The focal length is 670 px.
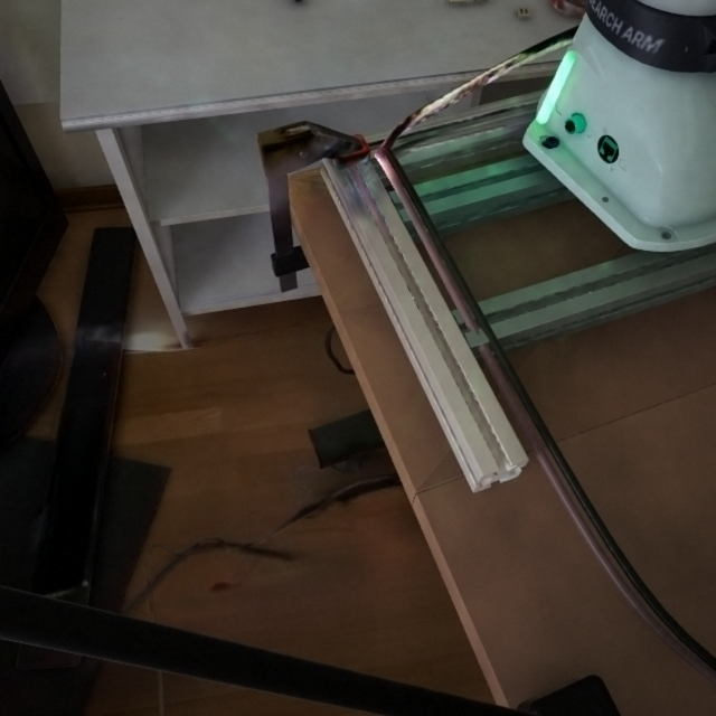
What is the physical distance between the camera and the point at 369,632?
3.701ft

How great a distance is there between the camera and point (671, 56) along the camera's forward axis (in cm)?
49.0

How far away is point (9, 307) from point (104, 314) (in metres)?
0.176

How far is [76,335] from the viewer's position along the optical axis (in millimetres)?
1365

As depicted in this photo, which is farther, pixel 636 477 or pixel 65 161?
pixel 65 161

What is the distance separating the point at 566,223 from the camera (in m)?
0.633

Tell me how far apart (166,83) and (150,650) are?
31.32 inches

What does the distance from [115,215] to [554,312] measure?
4.215ft

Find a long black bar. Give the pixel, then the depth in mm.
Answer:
(86, 443), 1249 mm

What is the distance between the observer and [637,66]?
506 millimetres

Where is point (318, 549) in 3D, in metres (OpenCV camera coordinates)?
(-0.071, 0.343, 1.193)

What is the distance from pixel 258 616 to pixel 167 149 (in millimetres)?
816

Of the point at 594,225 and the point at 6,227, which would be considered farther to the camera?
the point at 6,227

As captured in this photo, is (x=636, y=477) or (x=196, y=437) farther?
(x=196, y=437)

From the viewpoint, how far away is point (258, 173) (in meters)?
1.129

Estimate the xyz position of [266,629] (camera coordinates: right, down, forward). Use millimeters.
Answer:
(-154, 457, 1126)

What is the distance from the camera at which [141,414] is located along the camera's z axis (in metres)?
1.312

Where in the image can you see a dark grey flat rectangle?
(112, 558)

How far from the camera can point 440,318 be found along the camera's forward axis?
53.1cm
